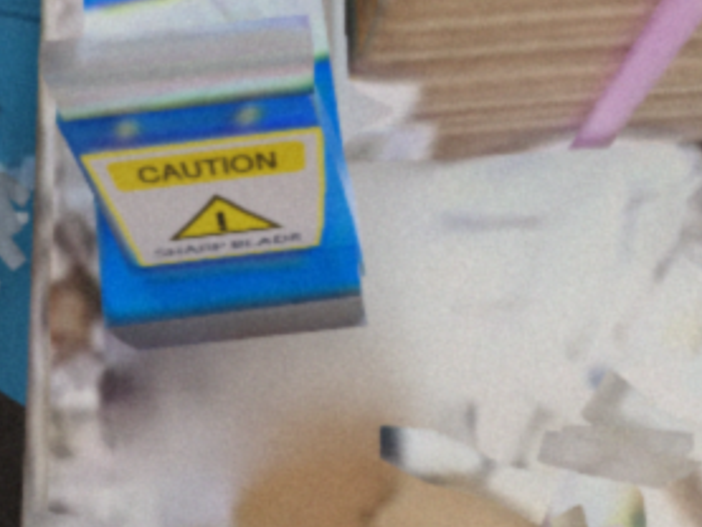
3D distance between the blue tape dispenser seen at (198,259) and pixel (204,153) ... 2.0 inches
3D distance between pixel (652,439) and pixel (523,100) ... 3.4 inches
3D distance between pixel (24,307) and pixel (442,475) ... 35.5 inches
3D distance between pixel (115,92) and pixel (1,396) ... 14.3 inches
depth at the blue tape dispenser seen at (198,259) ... 8.3 inches
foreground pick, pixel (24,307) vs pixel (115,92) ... pixel (115,92)
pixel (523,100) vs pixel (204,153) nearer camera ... pixel (204,153)
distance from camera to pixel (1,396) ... 18.1 inches
